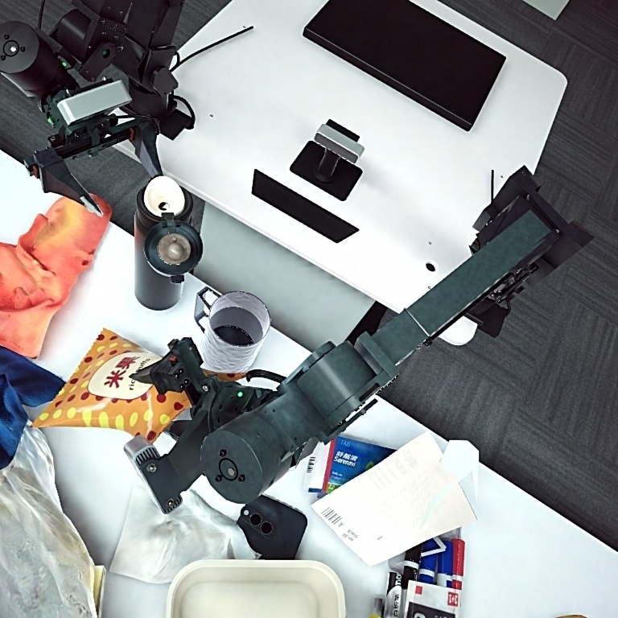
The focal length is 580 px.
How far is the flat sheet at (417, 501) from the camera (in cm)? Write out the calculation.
True span ~ 18.8 cm
Edges: (348, 546), (478, 463)
Span in pixels = sqrt((478 - 348)**2 + (546 - 463)**2) = 154 px
Depth = focal length * true span / span in pixels = 580 * 18.8 / 154 = 70.8 cm
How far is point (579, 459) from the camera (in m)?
1.750
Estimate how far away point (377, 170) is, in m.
1.023
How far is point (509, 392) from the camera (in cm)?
179.7
